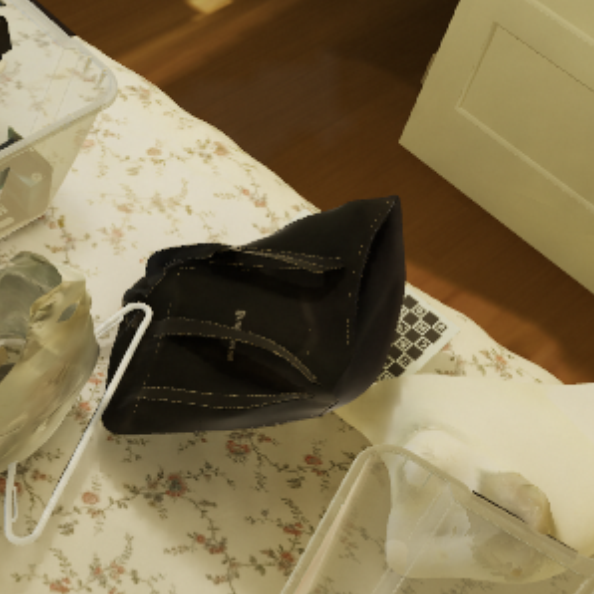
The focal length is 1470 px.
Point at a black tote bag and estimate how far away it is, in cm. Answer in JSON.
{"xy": [198, 353], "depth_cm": 195.1}
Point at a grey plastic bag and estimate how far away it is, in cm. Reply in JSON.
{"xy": [12, 417], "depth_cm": 176.8}
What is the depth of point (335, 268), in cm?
196.7
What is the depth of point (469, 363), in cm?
216.7
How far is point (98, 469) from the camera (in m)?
1.920
